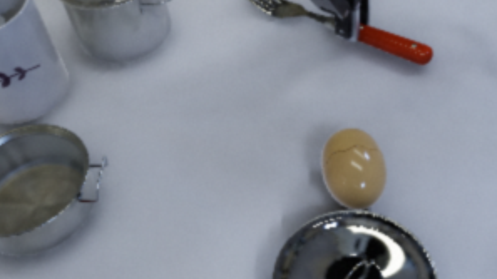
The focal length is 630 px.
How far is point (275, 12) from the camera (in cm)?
59.8
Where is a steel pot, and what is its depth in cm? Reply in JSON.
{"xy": [102, 30], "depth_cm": 54.9}
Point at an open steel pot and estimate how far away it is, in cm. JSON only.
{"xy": [22, 189], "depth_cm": 49.4}
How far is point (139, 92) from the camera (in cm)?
55.3
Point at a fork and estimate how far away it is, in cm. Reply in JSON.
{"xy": [367, 34], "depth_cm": 54.9}
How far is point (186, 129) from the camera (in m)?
0.519
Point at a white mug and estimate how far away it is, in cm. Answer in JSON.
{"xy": [10, 60], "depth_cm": 49.7}
